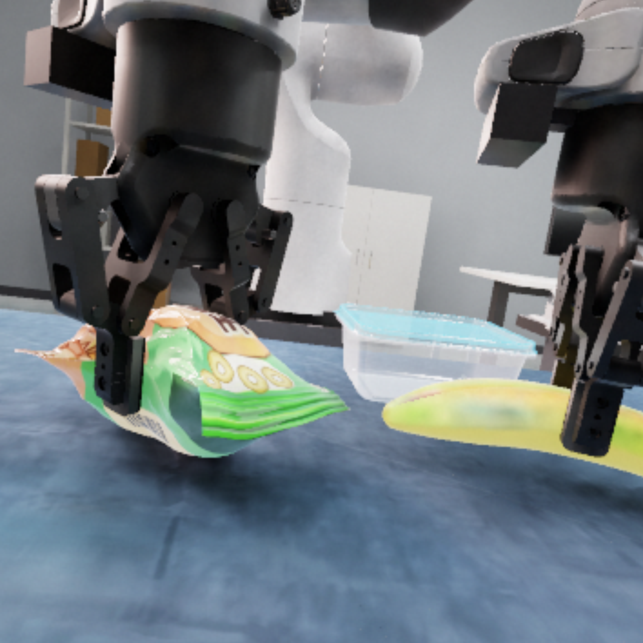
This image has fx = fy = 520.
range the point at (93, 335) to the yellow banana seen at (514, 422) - 0.222 m
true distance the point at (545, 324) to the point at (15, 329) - 0.743 m
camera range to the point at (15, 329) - 0.444 m
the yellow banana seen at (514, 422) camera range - 0.281 m
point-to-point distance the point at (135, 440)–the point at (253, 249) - 0.122 m
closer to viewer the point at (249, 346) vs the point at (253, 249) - The point at (249, 346)
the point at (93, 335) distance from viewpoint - 0.251 m
